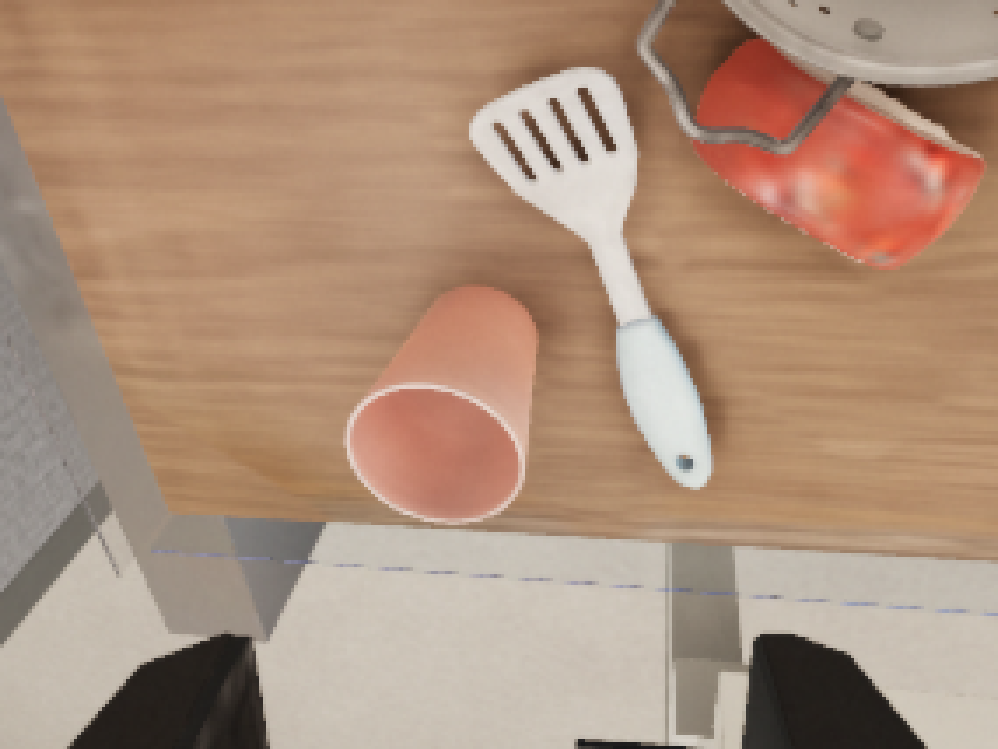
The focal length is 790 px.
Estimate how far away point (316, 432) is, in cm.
25.2
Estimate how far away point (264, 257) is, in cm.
22.0
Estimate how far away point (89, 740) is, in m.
0.072
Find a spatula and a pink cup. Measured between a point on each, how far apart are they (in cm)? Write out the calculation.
Spatula: at (653, 362), depth ≈ 20.7 cm
Pink cup: at (456, 407), depth ≈ 22.1 cm
Gap in the image plane ≈ 5.5 cm
Depth gap = 22.1 − 20.7 = 1.4 cm
Total distance = √(gap in the image plane² + depth gap²) = √(5.5² + 1.4²) = 5.7 cm
